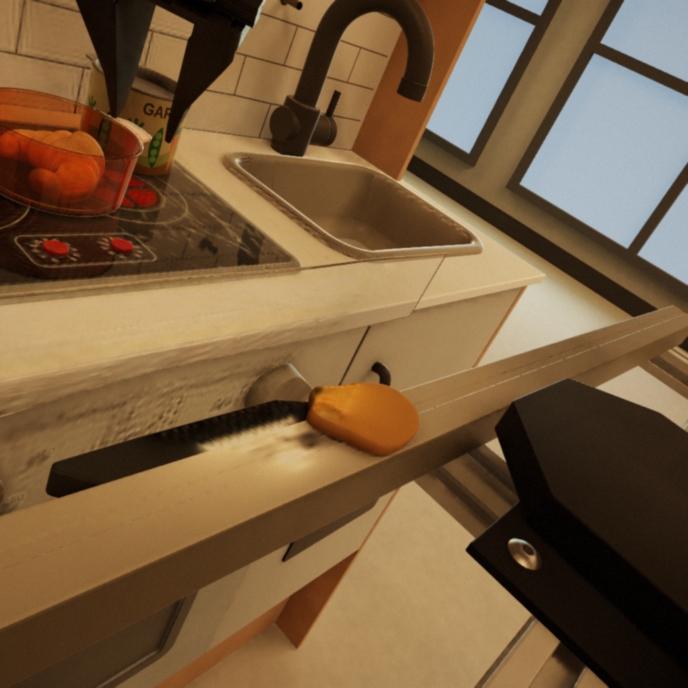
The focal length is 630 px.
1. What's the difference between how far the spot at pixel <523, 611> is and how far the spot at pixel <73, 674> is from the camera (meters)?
0.774 m
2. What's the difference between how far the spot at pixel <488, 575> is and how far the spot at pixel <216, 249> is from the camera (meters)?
0.884 m
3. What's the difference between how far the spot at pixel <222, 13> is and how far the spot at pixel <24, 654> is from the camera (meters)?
0.186 m
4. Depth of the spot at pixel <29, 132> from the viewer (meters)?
0.366 m
